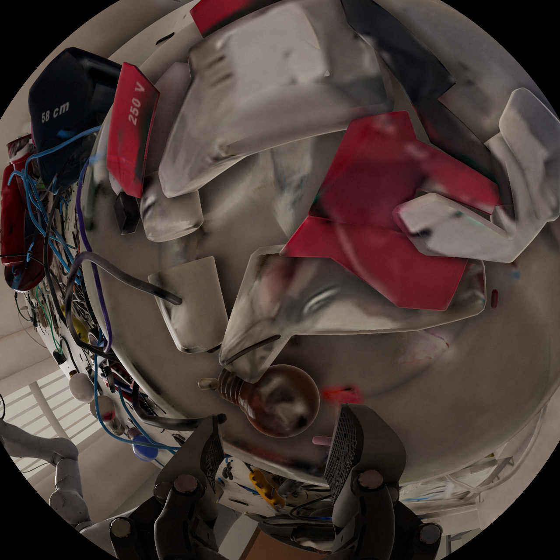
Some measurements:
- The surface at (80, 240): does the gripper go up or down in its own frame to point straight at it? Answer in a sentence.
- Go up.
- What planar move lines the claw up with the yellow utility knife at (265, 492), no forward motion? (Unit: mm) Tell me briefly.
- 15 mm left and 177 mm down.
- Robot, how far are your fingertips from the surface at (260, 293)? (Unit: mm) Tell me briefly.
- 69 mm, roughly.
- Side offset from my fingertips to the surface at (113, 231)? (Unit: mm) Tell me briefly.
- Estimate: 118 mm left.
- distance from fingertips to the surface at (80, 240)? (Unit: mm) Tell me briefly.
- Around 178 mm to the surface at (80, 240).
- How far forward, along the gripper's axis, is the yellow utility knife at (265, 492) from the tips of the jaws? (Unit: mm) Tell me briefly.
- 32 mm along the approach axis.
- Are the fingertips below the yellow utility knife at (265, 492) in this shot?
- No.
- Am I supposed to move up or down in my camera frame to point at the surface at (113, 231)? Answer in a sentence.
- Move up in the image.
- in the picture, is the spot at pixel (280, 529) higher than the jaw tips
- No.
